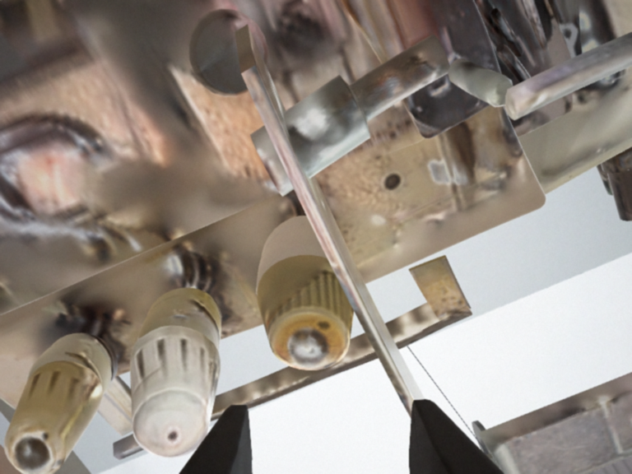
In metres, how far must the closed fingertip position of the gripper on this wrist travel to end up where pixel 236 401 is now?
0.102

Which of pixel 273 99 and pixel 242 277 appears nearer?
pixel 273 99

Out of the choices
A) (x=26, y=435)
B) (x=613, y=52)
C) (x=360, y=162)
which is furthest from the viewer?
(x=360, y=162)

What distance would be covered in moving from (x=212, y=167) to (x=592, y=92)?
0.099 m

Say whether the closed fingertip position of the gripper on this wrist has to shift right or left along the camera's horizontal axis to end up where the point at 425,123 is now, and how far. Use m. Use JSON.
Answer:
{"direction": "right", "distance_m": 0.022}

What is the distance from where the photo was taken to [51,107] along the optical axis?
144mm

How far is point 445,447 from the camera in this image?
90 millimetres

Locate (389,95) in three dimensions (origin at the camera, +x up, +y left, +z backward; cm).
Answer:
(2.4, -1.3, -11.8)

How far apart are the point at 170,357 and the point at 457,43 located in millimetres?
88

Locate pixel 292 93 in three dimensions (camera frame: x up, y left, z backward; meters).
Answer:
(0.031, 0.005, -0.150)

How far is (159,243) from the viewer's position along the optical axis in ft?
0.546

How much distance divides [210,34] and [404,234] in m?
0.072

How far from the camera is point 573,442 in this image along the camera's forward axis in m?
0.152

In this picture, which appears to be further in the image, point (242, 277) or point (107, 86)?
point (242, 277)

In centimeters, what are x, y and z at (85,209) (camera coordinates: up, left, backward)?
(0.6, 5.2, -15.7)

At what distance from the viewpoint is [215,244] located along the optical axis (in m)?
0.167

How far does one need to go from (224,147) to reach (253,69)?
2.12 inches

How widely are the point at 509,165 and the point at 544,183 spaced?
2.9 centimetres

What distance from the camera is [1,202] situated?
15.3cm

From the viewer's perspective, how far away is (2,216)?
15.5 cm

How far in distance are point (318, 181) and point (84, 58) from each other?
58 millimetres

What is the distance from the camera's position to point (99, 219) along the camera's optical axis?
159mm

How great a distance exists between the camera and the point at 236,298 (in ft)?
0.582

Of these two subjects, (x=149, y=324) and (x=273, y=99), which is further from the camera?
(x=149, y=324)

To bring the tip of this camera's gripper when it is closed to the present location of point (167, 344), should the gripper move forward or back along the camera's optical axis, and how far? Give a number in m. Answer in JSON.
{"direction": "forward", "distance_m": 0.030}

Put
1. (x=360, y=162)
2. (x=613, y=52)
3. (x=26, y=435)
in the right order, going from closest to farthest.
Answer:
(x=613, y=52) → (x=26, y=435) → (x=360, y=162)

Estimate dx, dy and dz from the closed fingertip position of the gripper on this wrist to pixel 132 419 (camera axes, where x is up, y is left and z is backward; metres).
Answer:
(-0.003, 0.037, -0.019)
